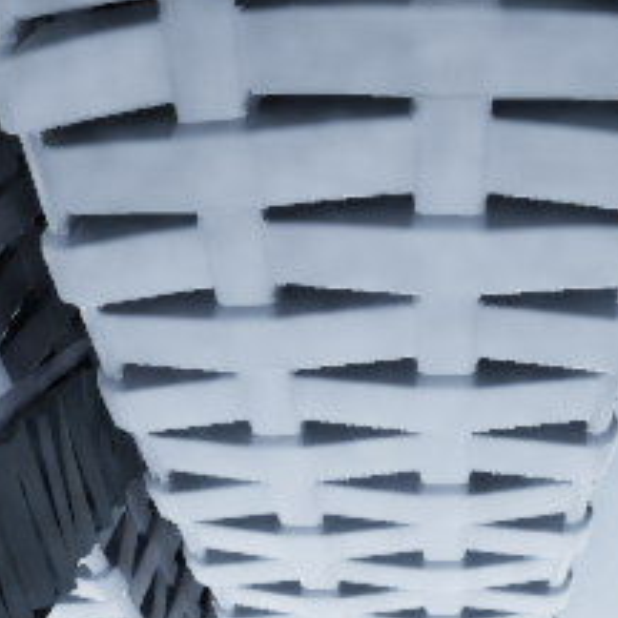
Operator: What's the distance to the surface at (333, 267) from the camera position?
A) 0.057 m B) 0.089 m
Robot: A
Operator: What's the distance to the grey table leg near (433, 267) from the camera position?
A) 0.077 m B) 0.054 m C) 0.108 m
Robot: B
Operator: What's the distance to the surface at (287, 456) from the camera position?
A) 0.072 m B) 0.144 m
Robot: A
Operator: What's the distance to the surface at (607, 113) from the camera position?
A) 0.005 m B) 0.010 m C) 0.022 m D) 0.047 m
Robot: D
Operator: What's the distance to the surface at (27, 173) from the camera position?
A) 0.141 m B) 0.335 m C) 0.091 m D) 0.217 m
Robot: C
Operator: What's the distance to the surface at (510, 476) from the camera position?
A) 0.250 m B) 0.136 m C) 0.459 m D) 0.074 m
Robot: D
